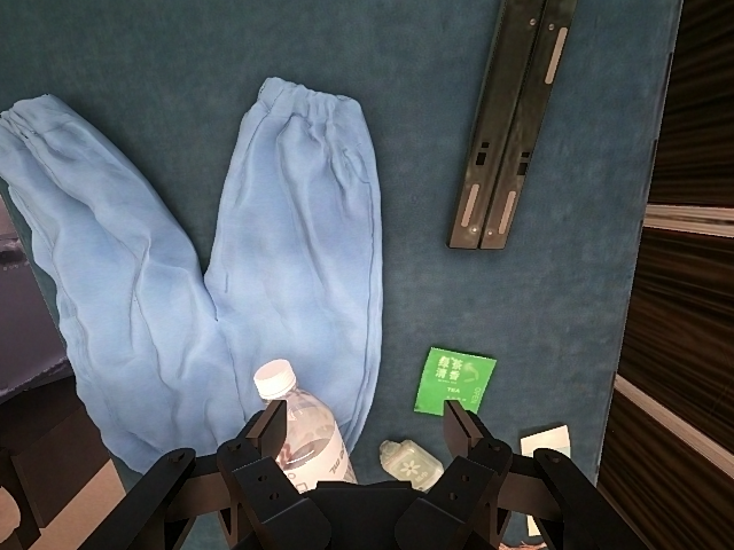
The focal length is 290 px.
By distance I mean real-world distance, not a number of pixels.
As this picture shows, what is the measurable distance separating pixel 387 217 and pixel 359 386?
0.681 ft

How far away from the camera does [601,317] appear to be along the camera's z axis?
35.7 centimetres

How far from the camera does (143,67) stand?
0.275 metres

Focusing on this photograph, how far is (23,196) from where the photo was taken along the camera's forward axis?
0.280 meters

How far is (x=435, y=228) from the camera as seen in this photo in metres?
0.323

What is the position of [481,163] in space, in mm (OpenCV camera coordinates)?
(115, -112, 289)

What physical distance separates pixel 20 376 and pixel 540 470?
669 millimetres

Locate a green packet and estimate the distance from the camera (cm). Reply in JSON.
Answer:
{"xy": [463, 375], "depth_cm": 36.5}

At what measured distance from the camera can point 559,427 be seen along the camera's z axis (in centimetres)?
39.1

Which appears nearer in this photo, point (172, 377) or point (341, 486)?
point (341, 486)

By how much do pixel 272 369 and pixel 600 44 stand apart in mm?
424

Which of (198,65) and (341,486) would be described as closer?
(341,486)

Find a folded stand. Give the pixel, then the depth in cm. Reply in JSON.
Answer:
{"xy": [516, 34], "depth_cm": 26.0}

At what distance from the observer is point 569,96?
28.9 cm

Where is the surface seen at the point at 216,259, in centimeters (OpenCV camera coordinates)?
(-16.0, -1.6, 30.7)

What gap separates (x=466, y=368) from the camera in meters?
0.363

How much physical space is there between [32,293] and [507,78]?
28.14 inches

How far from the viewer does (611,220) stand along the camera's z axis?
32.4 cm
